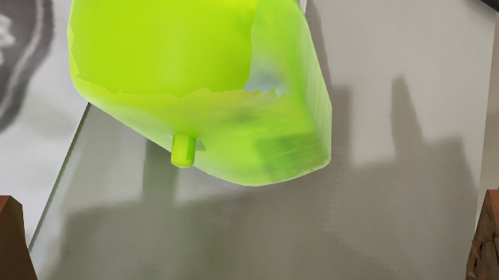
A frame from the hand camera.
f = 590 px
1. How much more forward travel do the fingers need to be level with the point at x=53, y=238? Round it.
5 centimeters.
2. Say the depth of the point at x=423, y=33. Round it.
33 centimeters.
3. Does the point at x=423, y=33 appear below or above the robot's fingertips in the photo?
Above.
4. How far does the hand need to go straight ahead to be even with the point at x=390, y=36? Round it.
20 centimeters.
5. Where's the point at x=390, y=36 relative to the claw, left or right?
Right.
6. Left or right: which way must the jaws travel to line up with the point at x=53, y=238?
Left.
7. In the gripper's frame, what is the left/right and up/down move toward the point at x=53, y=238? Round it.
Left 7 centimeters, down 6 centimeters.
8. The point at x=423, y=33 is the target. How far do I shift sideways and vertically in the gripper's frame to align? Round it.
Right 8 centimeters, down 7 centimeters.
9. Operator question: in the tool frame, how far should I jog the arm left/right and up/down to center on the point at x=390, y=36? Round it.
Right 6 centimeters, down 6 centimeters.
